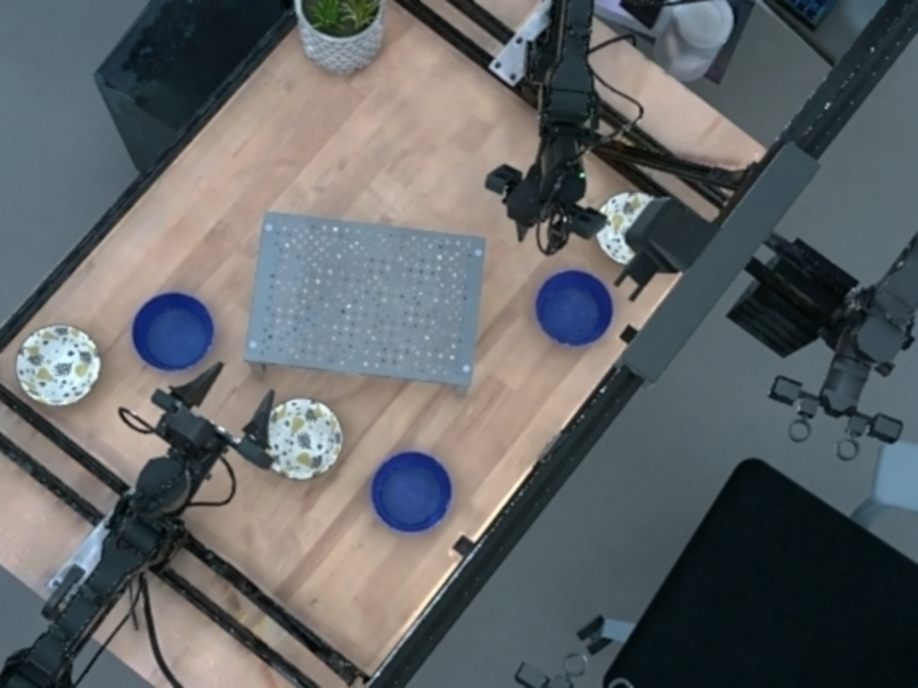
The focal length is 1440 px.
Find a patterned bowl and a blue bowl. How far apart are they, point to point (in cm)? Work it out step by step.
Patterned bowl: pixel (74, 373), depth ~ 209.5 cm
Blue bowl: pixel (418, 478), depth ~ 212.0 cm
Offset in the image plane ~ 52.4 cm
Depth offset = 212.0 - 209.5 = 2.5 cm
Distance = sqrt(offset in the image plane**2 + depth offset**2) = sqrt(52.4**2 + 2.5**2) = 52.5 cm
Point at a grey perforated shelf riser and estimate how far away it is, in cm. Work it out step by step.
Position in the image: (257, 335)
Edges: (253, 292), (478, 318)
Size in the image = sqrt((478 - 253)**2 + (318 - 292)**2) = 226 px
Actual size ~ 31.7 cm
Distance from the camera = focal length * actual size / size in the image = 1440 * 31.7 / 226 = 202.0 cm
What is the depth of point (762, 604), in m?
2.473
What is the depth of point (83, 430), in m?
2.090
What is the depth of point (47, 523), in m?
2.061
